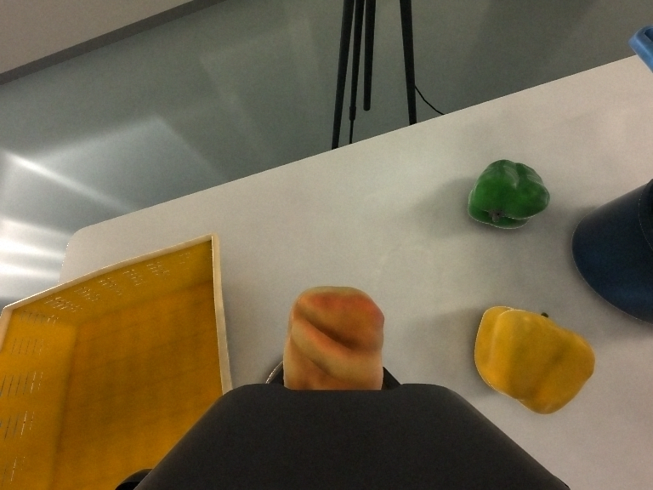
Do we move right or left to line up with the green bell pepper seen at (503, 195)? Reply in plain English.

Confirmed: right.

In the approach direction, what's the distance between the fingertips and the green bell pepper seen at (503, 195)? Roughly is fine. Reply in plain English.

Roughly 13 centimeters.

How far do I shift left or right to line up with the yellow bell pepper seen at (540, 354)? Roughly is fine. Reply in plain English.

Roughly 19 centimeters to the right.

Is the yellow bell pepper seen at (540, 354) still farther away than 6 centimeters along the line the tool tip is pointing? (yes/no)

No

